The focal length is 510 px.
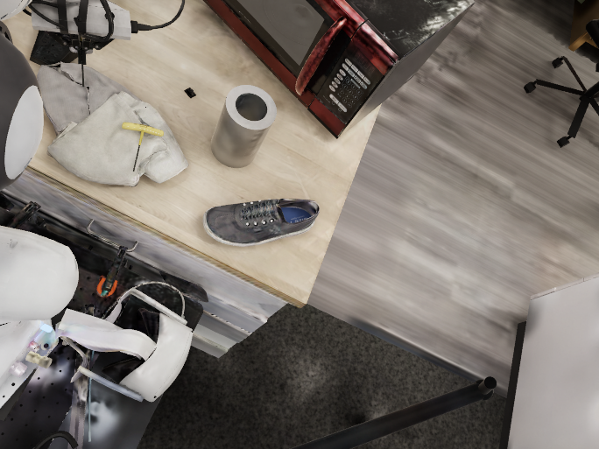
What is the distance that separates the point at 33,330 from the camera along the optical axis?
2.673 ft

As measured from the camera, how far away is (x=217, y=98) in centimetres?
113.4

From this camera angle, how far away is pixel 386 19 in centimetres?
99.1

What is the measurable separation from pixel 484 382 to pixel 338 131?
2.043 feet

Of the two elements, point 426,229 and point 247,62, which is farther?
point 426,229

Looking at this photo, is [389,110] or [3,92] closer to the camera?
[3,92]

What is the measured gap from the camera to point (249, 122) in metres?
0.951

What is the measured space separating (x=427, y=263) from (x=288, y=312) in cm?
69.3

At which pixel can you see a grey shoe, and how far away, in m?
(300, 213), 1.070 m

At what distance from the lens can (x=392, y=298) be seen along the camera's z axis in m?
2.092

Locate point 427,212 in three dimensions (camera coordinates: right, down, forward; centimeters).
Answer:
(58.9, -5.6, 233.1)

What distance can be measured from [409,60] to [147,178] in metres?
0.589

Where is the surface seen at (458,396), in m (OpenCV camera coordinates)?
(0.254, 0.274, 0.809)

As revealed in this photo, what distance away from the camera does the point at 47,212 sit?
3.613ft

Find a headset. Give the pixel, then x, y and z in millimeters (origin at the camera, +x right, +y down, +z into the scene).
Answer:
(131, 373), at (-296, 263, 886)

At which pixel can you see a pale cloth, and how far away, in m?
(96,143), 0.944 m

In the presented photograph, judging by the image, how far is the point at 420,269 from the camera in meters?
2.195

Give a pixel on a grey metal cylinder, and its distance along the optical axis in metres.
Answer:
[238, 144], 0.996 metres

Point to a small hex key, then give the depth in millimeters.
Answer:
[130, 126], 983 millimeters

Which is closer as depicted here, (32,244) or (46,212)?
(32,244)

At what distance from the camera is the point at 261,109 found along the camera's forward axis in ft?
3.291

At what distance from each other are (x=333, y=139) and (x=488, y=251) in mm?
1443
